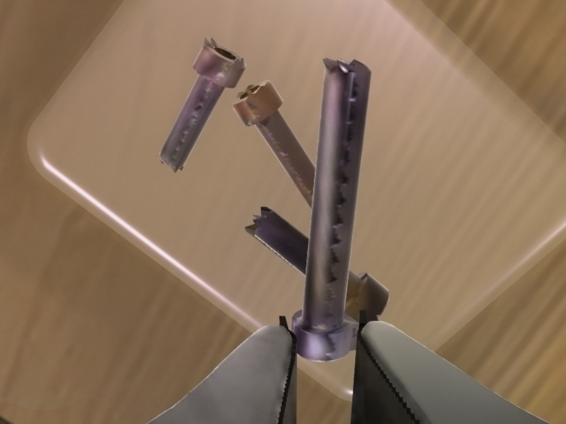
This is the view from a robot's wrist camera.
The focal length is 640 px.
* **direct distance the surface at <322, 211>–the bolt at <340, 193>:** 0.3 cm
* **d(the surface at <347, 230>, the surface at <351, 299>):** 6.5 cm
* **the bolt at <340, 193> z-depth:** 7.2 cm
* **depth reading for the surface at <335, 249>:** 7.4 cm
